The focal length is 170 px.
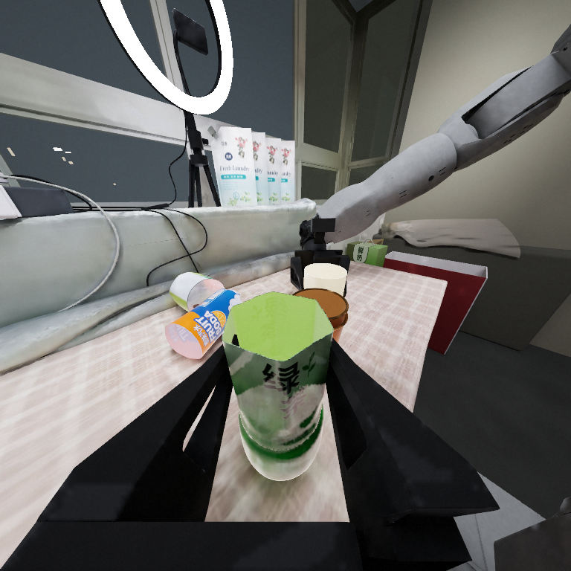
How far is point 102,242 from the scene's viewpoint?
30.8 cm

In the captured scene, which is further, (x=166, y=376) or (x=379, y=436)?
(x=166, y=376)

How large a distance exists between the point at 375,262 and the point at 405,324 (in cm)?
62.6

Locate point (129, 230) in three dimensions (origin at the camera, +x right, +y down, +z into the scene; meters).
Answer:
(-0.304, -0.108, 0.329)

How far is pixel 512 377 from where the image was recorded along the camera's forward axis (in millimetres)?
793

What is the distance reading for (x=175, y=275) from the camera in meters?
0.40

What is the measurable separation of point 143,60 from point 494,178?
58.02 inches

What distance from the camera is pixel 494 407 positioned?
0.68m

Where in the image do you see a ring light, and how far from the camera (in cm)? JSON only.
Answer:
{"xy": [184, 33], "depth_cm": 35.1}

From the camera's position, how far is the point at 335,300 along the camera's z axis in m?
0.23

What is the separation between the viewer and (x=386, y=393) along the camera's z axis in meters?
0.06

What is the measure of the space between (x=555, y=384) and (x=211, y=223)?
156.7cm

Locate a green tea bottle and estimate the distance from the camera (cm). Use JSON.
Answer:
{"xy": [282, 407], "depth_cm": 8.4}

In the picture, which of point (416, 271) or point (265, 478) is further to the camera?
point (416, 271)

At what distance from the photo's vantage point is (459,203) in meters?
0.99

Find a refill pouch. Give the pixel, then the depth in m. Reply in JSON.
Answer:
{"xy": [224, 148], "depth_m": 0.527}

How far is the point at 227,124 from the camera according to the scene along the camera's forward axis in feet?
3.55

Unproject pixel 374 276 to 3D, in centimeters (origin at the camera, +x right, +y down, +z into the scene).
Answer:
(27.1, -2.6, 51.3)

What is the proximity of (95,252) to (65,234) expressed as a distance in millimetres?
41

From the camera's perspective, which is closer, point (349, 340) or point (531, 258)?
point (349, 340)
